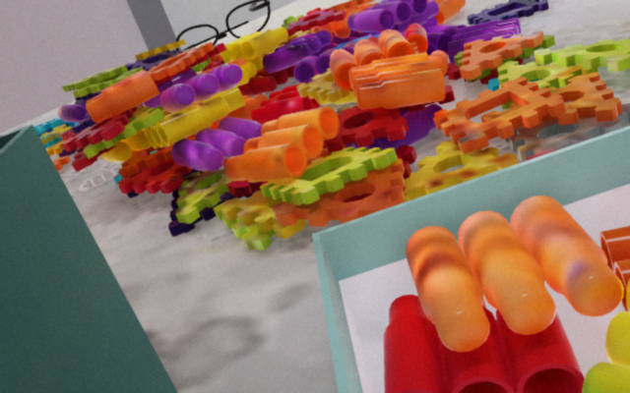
[request] Depth ordering question: the spot at pixel x=261, y=59 in front of the spot at pixel x=434, y=119 relative to the camera? True or false?
[reply] false
[request] I want to know how far the spot at pixel x=571, y=71 is from the camera. (in mm)
[reply] 310 mm
[request] Work out which of the spot at pixel x=572, y=359 and the spot at pixel x=575, y=175 is closer to the camera.
[reply] the spot at pixel x=572, y=359
[request] What's the camera's distance to the spot at pixel x=217, y=55? (in mm)
[reply] 639 mm
[request] the depth at the spot at pixel x=206, y=184? (in mm)
[reply] 348 mm
[request] What's the 3D distance the spot at pixel x=571, y=71 to the spot at pixel x=206, y=184? (in mm)
[reply] 196 mm
